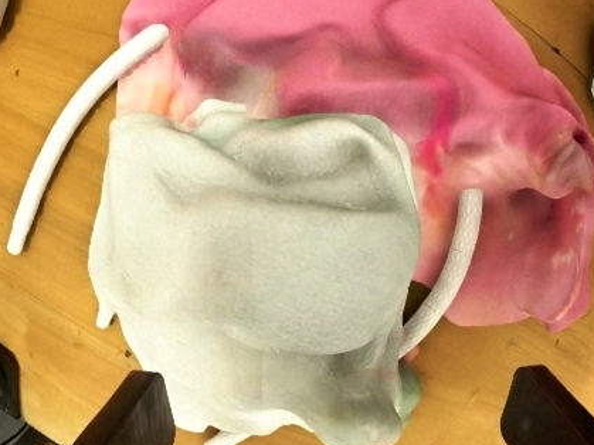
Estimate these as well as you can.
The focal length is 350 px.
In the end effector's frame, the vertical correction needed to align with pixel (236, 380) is 40 mm down.
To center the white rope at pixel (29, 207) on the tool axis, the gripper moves 185 mm to the left and 41 mm up.
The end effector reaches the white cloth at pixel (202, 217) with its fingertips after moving 45 mm to the left, 37 mm up and 36 mm forward.
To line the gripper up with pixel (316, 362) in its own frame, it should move 6 mm to the left and 22 mm down.
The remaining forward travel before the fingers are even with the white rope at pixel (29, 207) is 93 mm.
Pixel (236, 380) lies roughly 80 mm from the fingertips.
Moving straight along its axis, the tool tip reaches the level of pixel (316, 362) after 42 mm.
